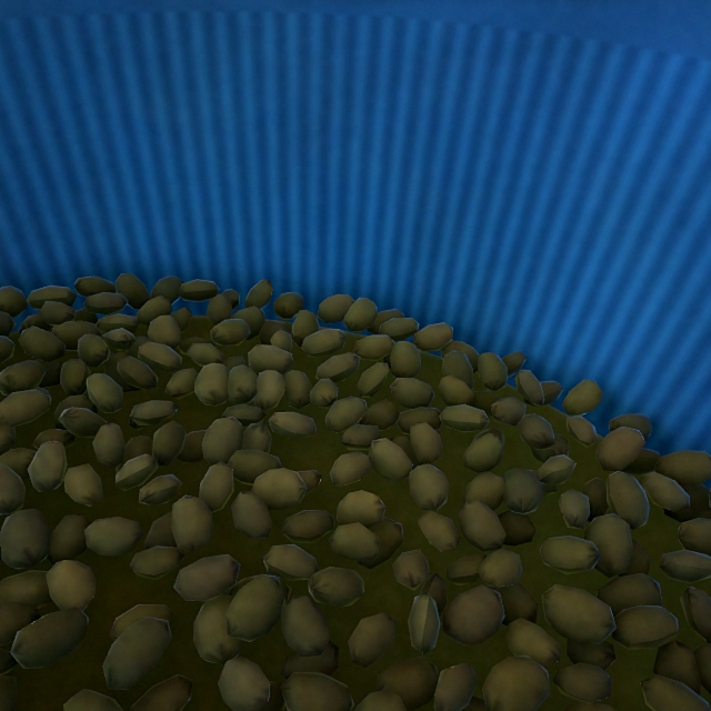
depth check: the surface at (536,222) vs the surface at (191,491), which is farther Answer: The more distant is the surface at (536,222).
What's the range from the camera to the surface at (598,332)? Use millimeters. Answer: 169 millimetres.
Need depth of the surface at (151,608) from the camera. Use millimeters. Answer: I'd estimate 118 millimetres.
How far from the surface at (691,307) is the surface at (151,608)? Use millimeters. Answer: Around 144 millimetres.
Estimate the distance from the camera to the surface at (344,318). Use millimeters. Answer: The surface at (344,318) sits about 190 millimetres away.
